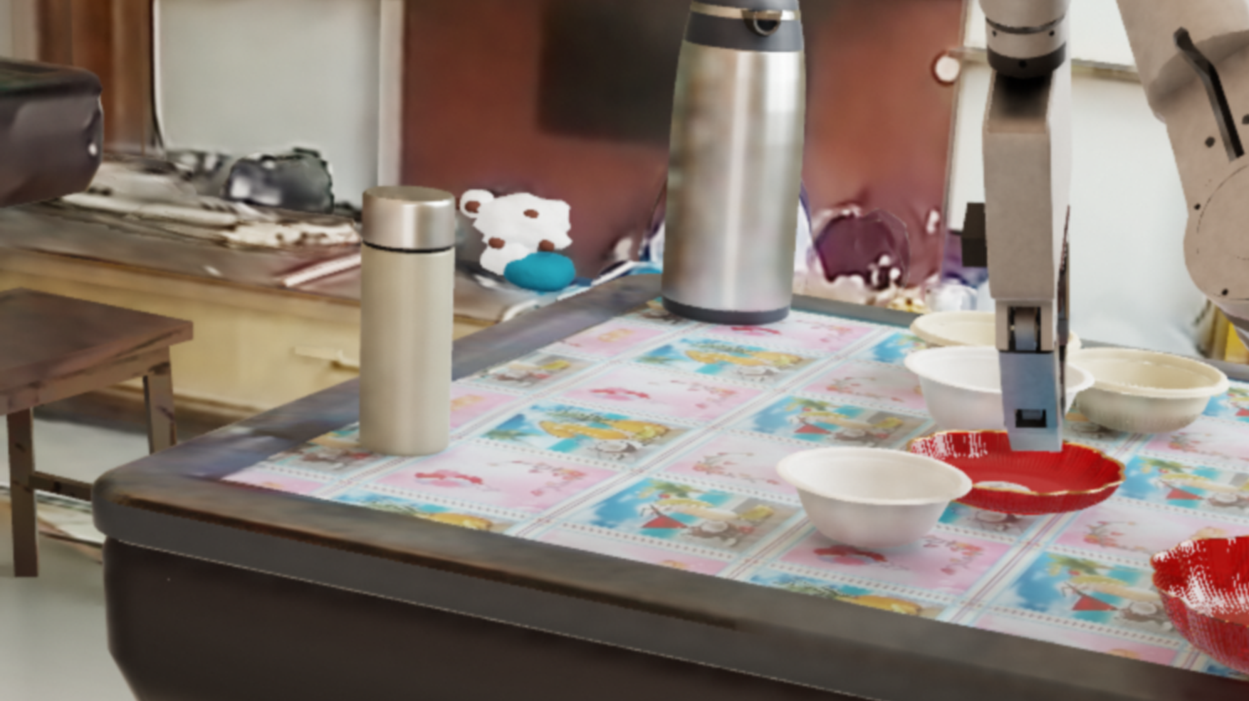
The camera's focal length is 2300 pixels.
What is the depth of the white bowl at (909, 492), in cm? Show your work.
Actual size ≈ 10.9 cm
Opposite edges: (799, 498), (959, 498)
Apparent size = 959 − 799 = 160 px
Depth = focal length × actual size / apparent size = 2300 × 10.9 / 160 = 156.7 cm
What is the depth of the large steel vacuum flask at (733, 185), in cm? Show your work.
Actual size ≈ 28.6 cm
Opposite edges: (724, 324), (745, 8)
Apparent size = √((745 − 724)² + (324 − 8)²) = 317 px
Depth = focal length × actual size / apparent size = 2300 × 28.6 / 317 = 207.5 cm
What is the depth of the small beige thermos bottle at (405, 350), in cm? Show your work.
Actual size ≈ 15.1 cm
Opposite edges: (402, 457), (408, 248)
Apparent size = √((408 − 402)² + (457 − 248)²) = 209 px
Depth = focal length × actual size / apparent size = 2300 × 15.1 / 209 = 166.2 cm
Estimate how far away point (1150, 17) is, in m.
1.142
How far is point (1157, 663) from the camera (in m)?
1.393
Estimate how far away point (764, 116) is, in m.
2.090
